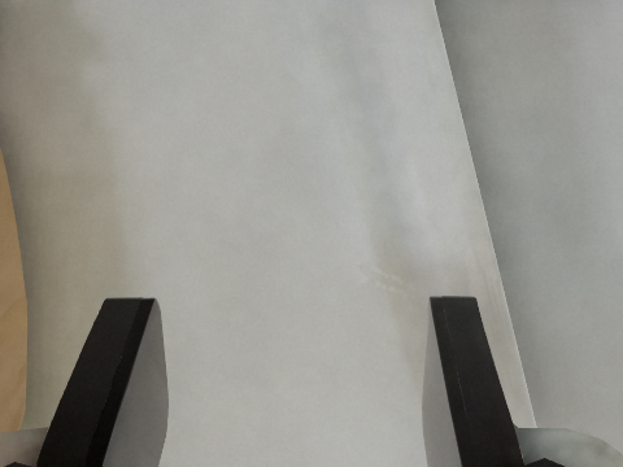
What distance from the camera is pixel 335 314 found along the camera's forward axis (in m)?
0.19

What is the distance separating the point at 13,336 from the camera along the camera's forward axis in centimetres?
17.7

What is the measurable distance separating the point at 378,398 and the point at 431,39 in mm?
75

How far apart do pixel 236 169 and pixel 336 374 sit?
0.158ft

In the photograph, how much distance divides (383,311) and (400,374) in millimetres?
15

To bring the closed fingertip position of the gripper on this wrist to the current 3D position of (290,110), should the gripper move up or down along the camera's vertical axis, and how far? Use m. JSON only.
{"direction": "up", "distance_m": 0.038}

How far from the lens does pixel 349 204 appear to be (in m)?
0.18

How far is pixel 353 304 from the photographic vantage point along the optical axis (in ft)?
0.63

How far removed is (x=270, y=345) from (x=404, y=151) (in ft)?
0.16

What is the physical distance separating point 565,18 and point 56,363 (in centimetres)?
12.7

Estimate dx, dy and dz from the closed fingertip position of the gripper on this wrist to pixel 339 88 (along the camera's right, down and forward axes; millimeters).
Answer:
(7, -42, 35)

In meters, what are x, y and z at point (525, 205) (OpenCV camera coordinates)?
(0.049, -0.006, 0.225)

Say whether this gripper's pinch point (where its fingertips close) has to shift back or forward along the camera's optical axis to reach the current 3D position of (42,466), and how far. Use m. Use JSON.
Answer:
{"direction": "back", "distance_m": 0.037}

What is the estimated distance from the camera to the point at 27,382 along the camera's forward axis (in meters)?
0.20

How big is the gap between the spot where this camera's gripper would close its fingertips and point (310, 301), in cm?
5.3

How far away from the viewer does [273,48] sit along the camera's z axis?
0.554 feet

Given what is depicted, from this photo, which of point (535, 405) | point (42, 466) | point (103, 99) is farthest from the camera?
point (535, 405)

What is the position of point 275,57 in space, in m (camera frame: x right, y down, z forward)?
(-0.006, -0.030, 0.170)

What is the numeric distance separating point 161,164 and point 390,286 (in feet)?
0.16

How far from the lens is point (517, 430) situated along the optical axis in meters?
0.11

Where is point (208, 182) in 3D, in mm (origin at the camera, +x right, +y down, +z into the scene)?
(-19, -9, 181)

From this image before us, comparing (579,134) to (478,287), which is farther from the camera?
(579,134)

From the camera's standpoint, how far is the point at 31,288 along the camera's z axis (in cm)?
19.2

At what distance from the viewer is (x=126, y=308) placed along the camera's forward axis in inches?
5.00

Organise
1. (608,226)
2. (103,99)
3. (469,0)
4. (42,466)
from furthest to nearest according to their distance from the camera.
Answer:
(608,226)
(469,0)
(103,99)
(42,466)

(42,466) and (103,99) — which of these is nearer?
(42,466)

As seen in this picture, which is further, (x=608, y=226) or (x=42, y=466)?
(x=608, y=226)
